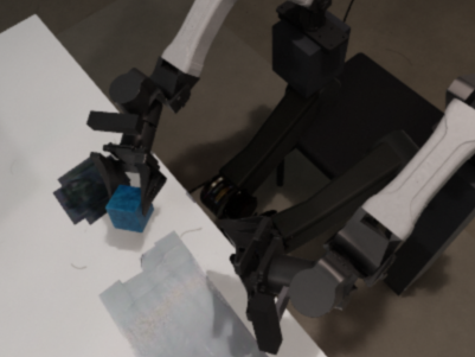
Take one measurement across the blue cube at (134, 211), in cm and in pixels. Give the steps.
Physical size ~ 7.9 cm
Endpoints: (110, 199), (149, 218)
Size in pixels = sqrt((149 - 110)**2 + (218 - 199)**2) = 43 px
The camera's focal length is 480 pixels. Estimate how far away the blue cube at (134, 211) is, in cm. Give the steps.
Depth = focal length * physical size / size in pixels = 480 * 7.9 / 43 = 88.2 cm
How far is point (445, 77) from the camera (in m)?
2.018
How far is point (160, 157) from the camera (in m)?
1.951
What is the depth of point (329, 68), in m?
1.270
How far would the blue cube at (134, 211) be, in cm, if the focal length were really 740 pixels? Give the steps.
Depth = focal length * physical size / size in pixels = 740 * 7.9 / 43 = 136.0 cm
